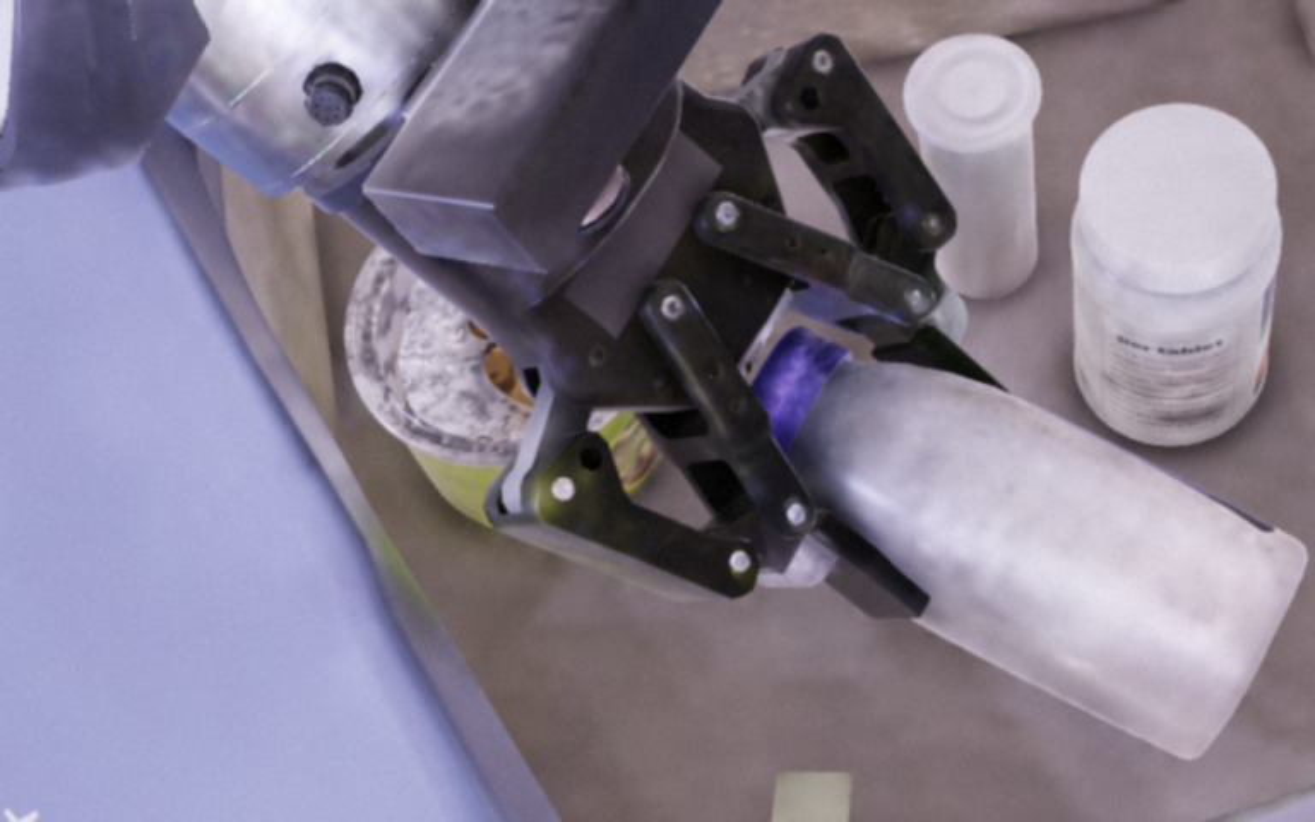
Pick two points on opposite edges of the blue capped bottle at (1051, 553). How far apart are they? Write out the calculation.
True size: about 11.8 cm
Edge pixels: (799, 427), (1262, 659)
Size in pixels = sqrt((1262 - 799)^2 + (659 - 427)^2) = 518 px
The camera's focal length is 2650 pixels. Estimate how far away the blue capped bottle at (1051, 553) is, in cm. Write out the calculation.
Depth = focal length * true size / size in pixels = 2650 * 11.8 / 518 = 60.4 cm
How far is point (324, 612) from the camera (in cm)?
58.4
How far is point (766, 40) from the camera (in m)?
0.772
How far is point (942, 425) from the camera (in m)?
0.613
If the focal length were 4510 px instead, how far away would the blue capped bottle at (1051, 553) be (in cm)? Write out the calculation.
Depth = focal length * true size / size in pixels = 4510 * 11.8 / 518 = 102.7 cm
